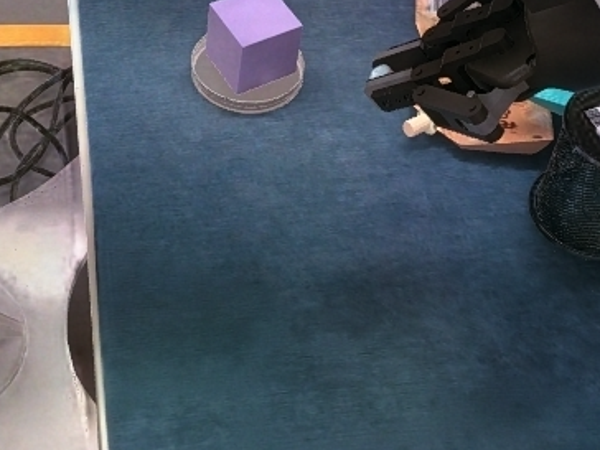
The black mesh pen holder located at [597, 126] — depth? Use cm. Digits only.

93.2

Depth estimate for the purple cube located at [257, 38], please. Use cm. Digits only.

99.9

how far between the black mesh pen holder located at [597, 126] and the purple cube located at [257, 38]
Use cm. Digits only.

24.5

